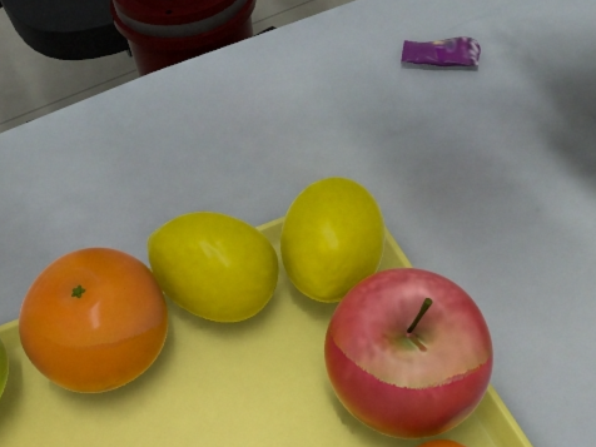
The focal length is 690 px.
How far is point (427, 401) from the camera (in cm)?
30.6
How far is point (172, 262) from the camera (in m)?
0.370
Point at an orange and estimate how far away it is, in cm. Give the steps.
Pixel: (85, 328)
Edge pixels: (19, 320), (167, 320)
Apparent span = 167 − 19 = 148 px
Physical span ≈ 7.4 cm
Distance from the camera = focal length × physical span / apparent span = 690 × 7.4 / 148 = 34.5 cm
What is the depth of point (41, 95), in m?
1.658
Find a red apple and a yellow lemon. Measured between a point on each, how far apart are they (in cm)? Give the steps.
Red apple: at (421, 358), depth ≈ 30.8 cm
Yellow lemon: at (185, 252), depth ≈ 36.8 cm
Difference across the image ≈ 12.1 cm
Depth difference = 36.8 − 30.8 = 6.0 cm
Total distance = √(difference across the image² + depth difference²) = √(12.1² + 6.0²) = 13.5 cm
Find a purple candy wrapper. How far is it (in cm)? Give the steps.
Pixel: (437, 51)
Edge pixels: (402, 51), (480, 51)
Apparent span = 480 − 402 = 78 px
Physical span ≈ 5.9 cm
Distance from the camera = focal length × physical span / apparent span = 690 × 5.9 / 78 = 52.2 cm
